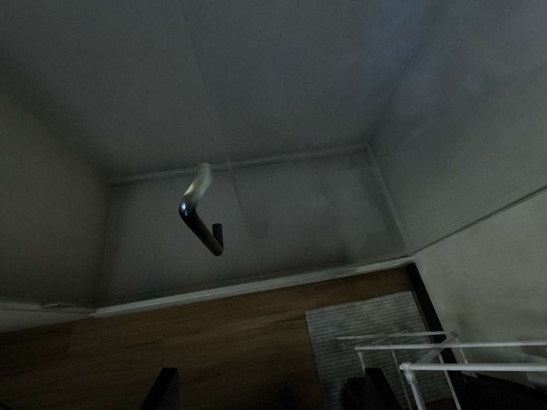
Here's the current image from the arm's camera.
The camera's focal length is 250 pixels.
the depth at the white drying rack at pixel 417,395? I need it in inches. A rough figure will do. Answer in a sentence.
Looking through the camera, the white drying rack at pixel 417,395 is about 21 inches away.
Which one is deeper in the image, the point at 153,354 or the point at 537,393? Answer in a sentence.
Between the point at 537,393 and the point at 153,354, the object deeper in the scene is the point at 153,354.
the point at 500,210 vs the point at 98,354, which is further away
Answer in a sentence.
Between the point at 500,210 and the point at 98,354, the object deeper in the scene is the point at 98,354.
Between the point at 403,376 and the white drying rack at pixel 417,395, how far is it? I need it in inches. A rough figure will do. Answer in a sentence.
The point at 403,376 lies at a distance from the white drying rack at pixel 417,395 of about 29 inches.
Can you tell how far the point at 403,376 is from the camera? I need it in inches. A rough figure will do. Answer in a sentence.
Measured from the camera, the point at 403,376 is 44 inches away.
